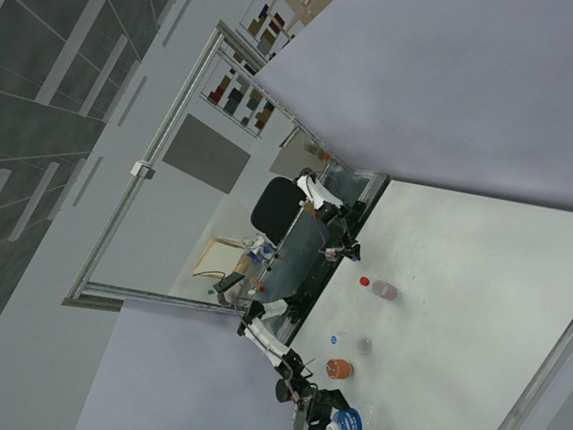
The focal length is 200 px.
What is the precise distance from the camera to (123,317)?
0.93m

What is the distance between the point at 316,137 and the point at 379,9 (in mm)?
776

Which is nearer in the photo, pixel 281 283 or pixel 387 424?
pixel 387 424

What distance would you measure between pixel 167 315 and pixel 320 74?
1.27m

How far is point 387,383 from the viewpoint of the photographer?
0.71 meters

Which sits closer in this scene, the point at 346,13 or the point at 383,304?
the point at 346,13

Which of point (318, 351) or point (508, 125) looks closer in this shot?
point (508, 125)

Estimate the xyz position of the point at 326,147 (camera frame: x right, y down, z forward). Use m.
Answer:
(0.260, -0.416, 1.213)

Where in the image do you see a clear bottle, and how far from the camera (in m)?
[385,289], 0.724 m

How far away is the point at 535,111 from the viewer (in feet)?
1.27

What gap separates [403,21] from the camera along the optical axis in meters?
0.39

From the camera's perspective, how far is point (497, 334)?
556mm

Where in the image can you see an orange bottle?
(341, 367)

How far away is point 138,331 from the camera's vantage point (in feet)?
2.96

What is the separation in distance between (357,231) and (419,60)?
2.648 feet

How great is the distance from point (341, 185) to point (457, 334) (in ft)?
3.11

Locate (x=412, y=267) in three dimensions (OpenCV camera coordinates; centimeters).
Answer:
(53.2, 21.3, 80.3)

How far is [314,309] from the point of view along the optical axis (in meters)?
1.10

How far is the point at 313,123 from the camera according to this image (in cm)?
104.3
